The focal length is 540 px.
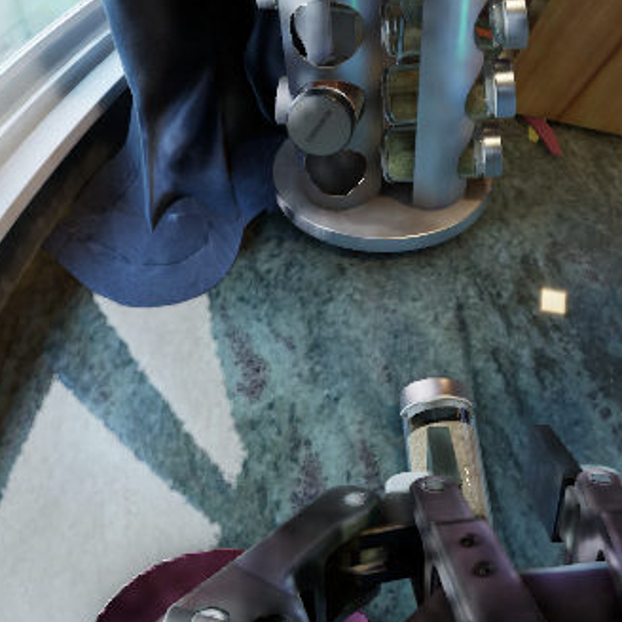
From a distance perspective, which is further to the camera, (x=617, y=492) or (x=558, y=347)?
(x=558, y=347)

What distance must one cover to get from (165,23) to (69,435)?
0.337 meters

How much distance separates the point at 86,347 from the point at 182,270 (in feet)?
0.335

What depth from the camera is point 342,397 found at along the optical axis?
0.356 meters

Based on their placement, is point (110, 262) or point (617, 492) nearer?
point (617, 492)

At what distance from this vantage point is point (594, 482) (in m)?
0.108

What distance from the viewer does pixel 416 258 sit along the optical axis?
42.2 cm

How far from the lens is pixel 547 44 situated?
443 mm

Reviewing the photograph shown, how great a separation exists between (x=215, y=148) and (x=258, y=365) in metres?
0.208

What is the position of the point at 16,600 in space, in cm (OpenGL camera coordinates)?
(-20.6, -18.8, -29.1)

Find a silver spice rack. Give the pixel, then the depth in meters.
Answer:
(355, 194), 0.411 meters

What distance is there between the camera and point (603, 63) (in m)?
0.436

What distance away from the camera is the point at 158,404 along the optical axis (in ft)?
1.211

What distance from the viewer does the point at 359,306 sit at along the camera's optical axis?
40.0 centimetres

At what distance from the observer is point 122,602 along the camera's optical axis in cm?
26.9

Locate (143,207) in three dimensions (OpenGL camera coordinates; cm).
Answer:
(-16.0, 9.8, -49.0)

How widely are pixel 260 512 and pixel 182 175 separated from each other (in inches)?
11.81

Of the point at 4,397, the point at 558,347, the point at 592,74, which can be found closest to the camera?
the point at 558,347
